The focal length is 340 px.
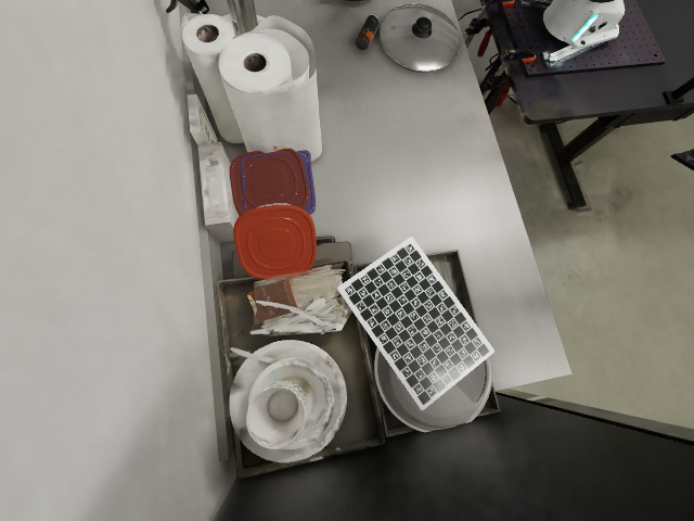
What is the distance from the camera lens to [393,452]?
0.640 m

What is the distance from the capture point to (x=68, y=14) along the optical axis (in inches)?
14.38

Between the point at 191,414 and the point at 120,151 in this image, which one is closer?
the point at 120,151

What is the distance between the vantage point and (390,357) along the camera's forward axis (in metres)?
0.701

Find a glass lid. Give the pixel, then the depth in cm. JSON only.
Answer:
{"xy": [423, 42], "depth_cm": 99.5}

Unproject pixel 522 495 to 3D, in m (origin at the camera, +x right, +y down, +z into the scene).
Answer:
(0.207, 0.278, 0.408)

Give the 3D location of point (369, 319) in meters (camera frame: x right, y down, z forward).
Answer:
(0.046, 0.122, 0.709)

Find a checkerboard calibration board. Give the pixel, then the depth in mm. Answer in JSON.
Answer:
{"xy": [422, 316], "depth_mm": 722}

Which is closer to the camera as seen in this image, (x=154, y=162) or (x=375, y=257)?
(x=154, y=162)

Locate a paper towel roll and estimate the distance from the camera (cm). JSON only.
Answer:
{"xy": [270, 106], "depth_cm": 65.9}

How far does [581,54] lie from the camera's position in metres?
1.010

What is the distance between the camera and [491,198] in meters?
0.926

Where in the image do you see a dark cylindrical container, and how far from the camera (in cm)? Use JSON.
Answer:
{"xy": [370, 24], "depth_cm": 98.1}

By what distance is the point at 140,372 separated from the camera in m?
0.399

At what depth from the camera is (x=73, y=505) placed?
10.50 inches

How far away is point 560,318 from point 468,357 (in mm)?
1415

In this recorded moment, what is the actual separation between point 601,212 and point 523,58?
1457 millimetres

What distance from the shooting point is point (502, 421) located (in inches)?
27.51

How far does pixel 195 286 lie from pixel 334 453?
0.417 meters

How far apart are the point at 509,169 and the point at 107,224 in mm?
2101

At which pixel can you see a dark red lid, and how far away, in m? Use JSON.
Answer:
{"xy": [280, 188], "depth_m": 0.782}

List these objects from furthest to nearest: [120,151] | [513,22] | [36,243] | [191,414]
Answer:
[513,22] > [191,414] > [120,151] > [36,243]
